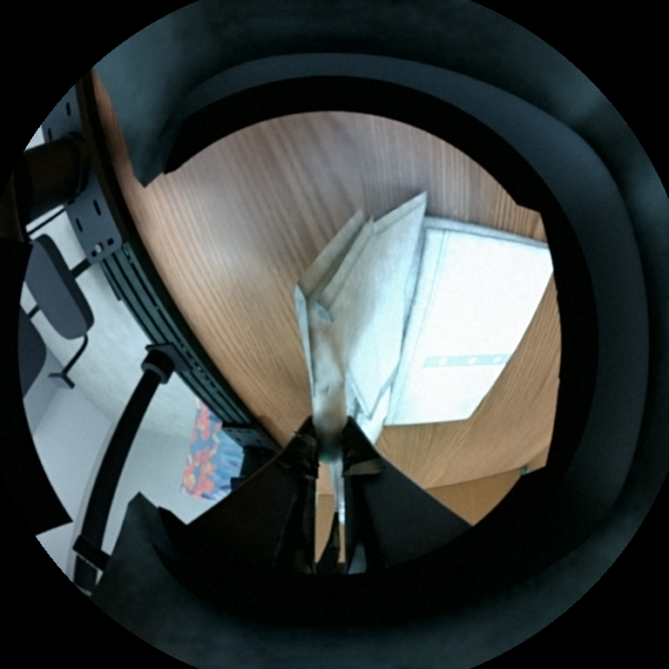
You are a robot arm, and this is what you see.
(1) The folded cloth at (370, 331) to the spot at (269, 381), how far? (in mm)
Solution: 194 millimetres or so.
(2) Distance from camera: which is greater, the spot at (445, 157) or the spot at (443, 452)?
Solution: That would be the spot at (443, 452).
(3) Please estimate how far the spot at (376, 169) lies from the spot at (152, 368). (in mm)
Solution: Roughly 296 millimetres.
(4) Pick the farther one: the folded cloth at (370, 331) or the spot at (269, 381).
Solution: The spot at (269, 381) is more distant.
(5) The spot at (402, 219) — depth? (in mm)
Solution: Around 124 millimetres.
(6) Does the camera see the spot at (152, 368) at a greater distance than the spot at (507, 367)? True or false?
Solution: False
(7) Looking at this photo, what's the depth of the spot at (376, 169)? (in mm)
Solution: It's 142 millimetres away.
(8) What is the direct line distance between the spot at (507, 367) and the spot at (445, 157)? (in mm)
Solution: Estimated: 265 millimetres.
